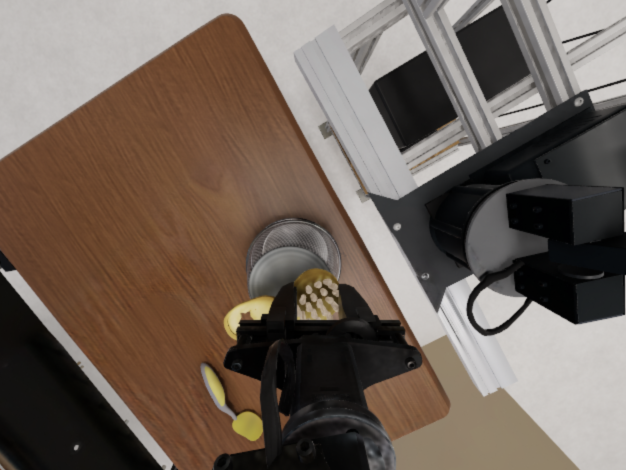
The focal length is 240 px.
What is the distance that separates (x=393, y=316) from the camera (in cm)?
33.3

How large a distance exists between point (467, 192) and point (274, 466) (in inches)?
9.97

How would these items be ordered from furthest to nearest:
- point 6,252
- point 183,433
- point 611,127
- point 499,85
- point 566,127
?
point 499,85
point 183,433
point 6,252
point 566,127
point 611,127

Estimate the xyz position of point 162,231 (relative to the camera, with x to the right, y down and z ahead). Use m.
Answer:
(-0.193, -0.007, 0.296)

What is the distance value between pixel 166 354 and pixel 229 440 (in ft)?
0.54

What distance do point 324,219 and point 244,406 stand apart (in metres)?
0.30

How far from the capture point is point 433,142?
0.909 feet

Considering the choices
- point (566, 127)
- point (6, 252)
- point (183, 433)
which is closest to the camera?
point (566, 127)

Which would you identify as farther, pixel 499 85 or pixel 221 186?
pixel 499 85

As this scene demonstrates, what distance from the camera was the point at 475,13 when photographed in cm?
44.4

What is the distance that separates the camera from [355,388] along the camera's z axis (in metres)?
0.10

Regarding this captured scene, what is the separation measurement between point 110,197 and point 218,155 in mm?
146

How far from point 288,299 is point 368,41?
0.29 metres

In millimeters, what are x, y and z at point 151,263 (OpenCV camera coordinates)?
(-212, 34, 305)

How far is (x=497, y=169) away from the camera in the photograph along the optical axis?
0.783 ft

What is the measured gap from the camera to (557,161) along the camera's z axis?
0.22 m

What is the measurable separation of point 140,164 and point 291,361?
29.8cm

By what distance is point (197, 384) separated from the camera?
350 mm

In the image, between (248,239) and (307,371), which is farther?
(248,239)

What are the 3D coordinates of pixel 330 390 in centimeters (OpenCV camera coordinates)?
(0.6, 6.1, 10.1)

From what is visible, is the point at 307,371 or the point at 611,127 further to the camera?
the point at 611,127

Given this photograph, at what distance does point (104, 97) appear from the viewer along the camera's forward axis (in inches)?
10.06

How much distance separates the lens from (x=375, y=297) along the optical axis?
0.33 metres
